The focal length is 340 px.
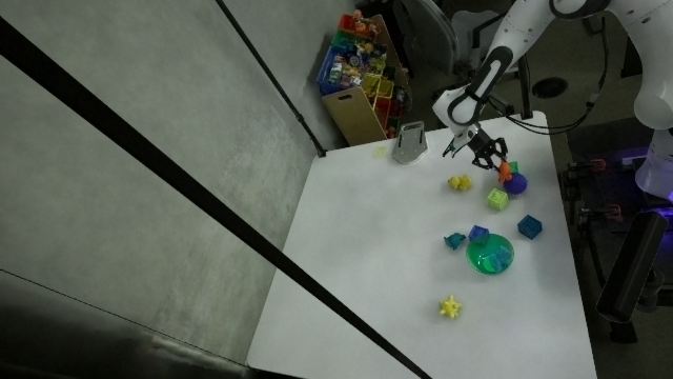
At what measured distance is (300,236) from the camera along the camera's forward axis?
5.695 ft

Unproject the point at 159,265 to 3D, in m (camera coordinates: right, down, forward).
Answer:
(-0.605, 0.260, 1.163)

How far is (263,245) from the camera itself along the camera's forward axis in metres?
0.291

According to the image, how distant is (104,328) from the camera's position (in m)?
1.000

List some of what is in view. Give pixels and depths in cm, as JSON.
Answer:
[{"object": "green bowl", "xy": [487, 245], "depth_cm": 123.4}, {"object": "purple ball", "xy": [511, 186], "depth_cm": 128.6}, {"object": "dark blue cube", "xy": [528, 226], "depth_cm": 118.5}, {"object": "gray metal plate", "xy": [414, 139], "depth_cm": 174.1}]

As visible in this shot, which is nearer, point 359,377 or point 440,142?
point 359,377

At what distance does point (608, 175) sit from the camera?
1.097 meters

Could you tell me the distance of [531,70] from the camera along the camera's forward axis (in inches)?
100.44

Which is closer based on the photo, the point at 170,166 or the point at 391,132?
the point at 170,166

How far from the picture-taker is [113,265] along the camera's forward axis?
3.402ft

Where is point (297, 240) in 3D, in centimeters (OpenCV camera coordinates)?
(-20.0, 25.9, 172.9)

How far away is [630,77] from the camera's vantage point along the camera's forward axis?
2.131m

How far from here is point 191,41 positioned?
1.377 metres

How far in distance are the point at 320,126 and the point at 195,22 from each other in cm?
114.3

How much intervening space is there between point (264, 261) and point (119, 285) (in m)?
0.655

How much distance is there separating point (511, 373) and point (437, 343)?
225 millimetres

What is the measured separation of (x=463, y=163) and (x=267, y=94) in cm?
102.5

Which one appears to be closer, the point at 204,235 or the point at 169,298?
the point at 169,298
